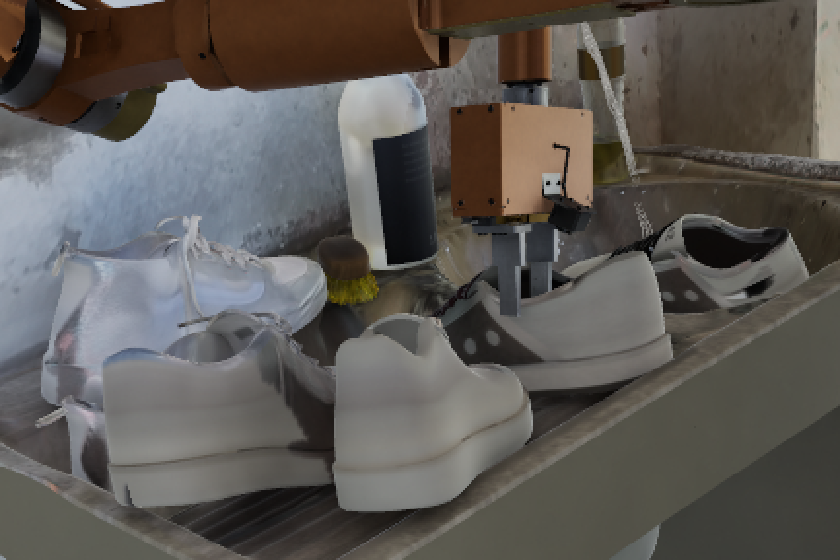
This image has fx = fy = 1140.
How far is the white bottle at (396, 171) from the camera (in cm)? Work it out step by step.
Actual size ≈ 9.1 cm
Endpoints: (346, 178), (431, 167)
Apparent size = √((431 − 346)² + (178 − 167)²) = 86 px
Distance from the camera = focal length × actual size / apparent size = 1140 × 9.1 / 86 = 120.6 cm
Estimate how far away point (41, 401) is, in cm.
104.2
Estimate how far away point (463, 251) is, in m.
1.348
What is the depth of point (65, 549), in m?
0.882
